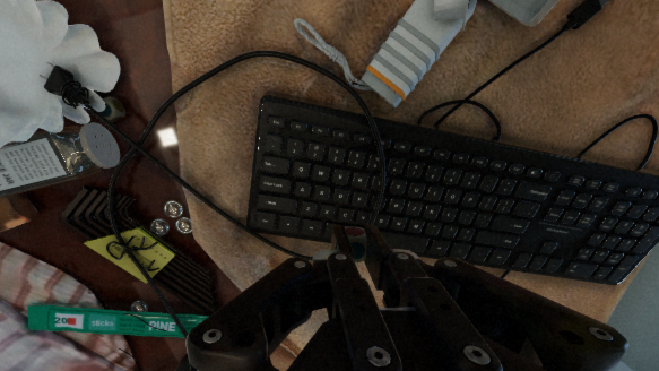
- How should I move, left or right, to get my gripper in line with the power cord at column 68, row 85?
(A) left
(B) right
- (A) left
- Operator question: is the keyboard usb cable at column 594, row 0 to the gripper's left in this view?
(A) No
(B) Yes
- (A) No
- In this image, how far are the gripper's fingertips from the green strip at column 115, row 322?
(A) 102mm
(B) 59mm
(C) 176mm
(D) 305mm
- (D) 305mm
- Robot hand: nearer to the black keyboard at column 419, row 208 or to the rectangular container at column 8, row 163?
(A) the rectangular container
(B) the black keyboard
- (B) the black keyboard
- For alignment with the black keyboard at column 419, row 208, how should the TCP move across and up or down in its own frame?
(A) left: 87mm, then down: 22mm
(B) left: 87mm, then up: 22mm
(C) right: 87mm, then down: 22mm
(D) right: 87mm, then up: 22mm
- (C) right: 87mm, then down: 22mm
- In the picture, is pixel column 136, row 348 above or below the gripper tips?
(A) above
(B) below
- (B) below
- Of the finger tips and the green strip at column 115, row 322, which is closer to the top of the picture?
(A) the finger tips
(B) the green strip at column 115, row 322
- (A) the finger tips
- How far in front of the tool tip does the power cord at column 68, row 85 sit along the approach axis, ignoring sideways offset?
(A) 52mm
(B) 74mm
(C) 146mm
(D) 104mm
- (D) 104mm
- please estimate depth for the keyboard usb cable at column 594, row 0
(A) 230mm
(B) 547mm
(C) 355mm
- (A) 230mm
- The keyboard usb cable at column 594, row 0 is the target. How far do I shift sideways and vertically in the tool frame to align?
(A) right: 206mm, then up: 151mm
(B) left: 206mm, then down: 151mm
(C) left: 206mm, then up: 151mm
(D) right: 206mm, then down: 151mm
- (A) right: 206mm, then up: 151mm
